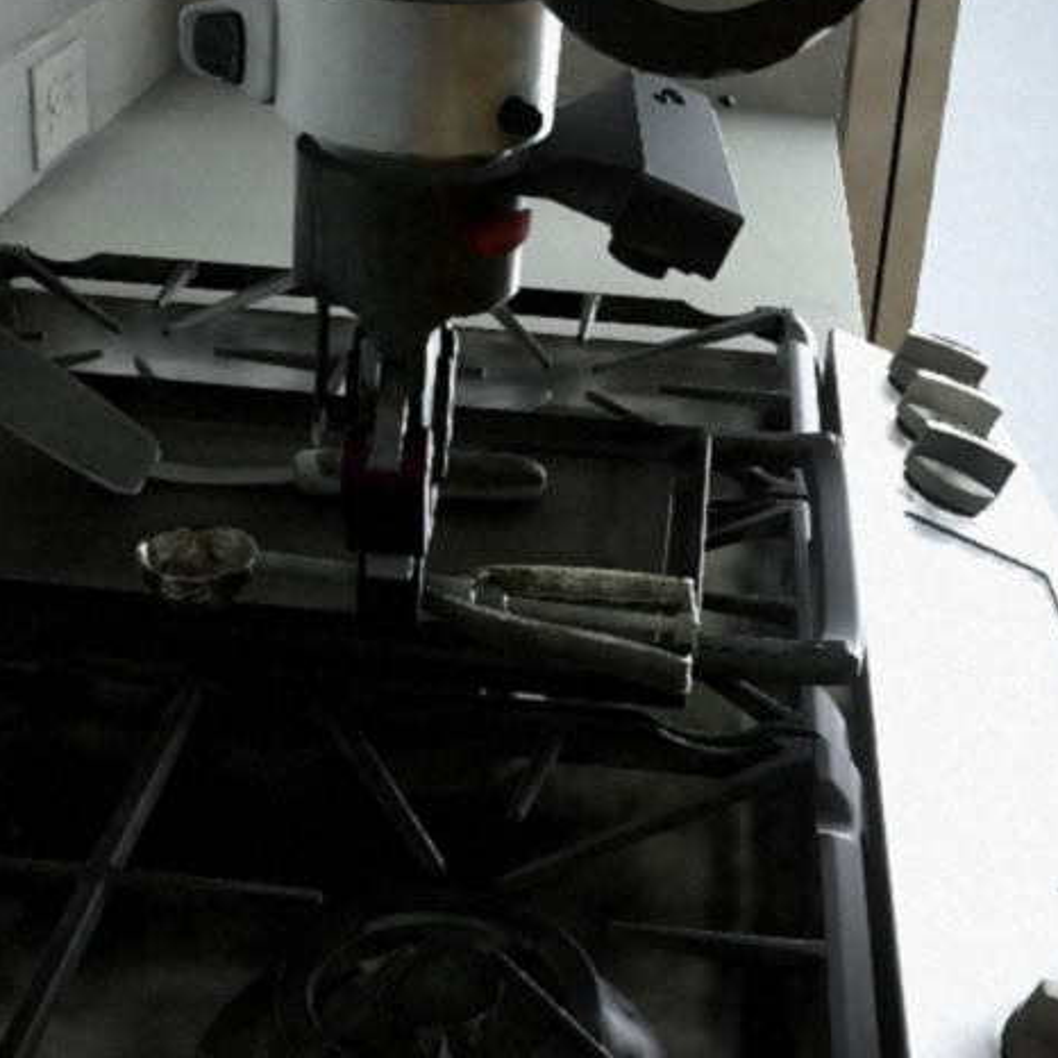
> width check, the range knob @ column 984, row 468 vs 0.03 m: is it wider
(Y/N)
Y
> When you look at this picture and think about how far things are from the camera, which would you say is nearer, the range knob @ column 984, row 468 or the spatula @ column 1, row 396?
spatula
